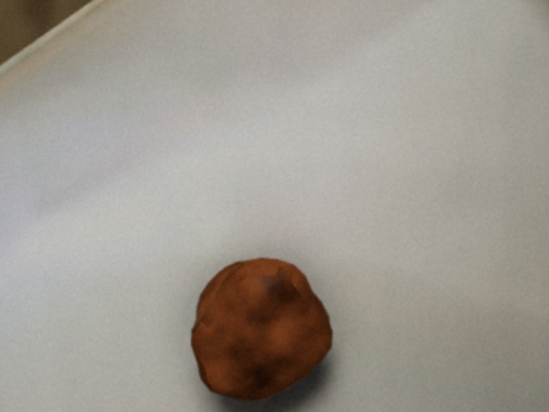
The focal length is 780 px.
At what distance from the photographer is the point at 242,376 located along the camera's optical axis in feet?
0.45

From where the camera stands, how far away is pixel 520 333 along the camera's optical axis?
0.15 metres

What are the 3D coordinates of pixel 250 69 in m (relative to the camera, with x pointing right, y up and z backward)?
(-0.004, 0.024, -0.139)

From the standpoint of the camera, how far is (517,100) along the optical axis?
0.14 meters

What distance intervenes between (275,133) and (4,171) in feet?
0.17

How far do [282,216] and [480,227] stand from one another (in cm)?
3.7

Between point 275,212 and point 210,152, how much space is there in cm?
1.7

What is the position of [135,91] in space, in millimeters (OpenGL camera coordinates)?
(-25, 21, -139)

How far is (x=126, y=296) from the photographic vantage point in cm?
15.0

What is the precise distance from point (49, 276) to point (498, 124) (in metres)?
0.09

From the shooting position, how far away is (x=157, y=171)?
0.471 ft

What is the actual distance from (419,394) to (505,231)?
37 mm

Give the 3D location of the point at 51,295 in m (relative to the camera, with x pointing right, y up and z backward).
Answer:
(-0.043, -0.017, -0.150)

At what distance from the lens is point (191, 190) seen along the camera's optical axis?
145 mm

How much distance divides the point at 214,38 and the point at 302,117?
21mm

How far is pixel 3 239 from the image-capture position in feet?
0.48

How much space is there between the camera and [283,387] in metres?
0.14

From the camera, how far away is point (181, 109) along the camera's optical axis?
14.0 centimetres
